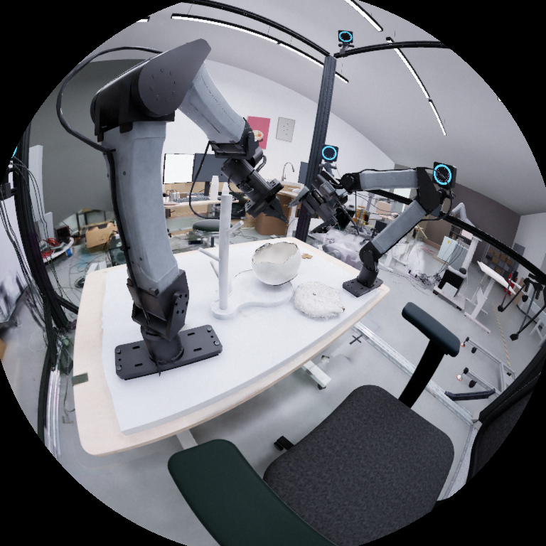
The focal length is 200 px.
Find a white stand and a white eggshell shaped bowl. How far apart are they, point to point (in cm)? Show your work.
White stand: pixel (250, 286), depth ≈ 51.8 cm
White eggshell shaped bowl: pixel (276, 271), depth ≈ 46.9 cm
Offset in the image plane ≈ 7.8 cm
Depth offset = 51.8 - 46.9 = 4.9 cm
Total distance = √(offset in the image plane² + depth offset²) = √(7.8² + 4.9²) = 9.2 cm
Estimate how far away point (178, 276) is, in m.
0.247
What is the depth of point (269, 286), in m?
0.532
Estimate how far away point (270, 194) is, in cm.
41.5
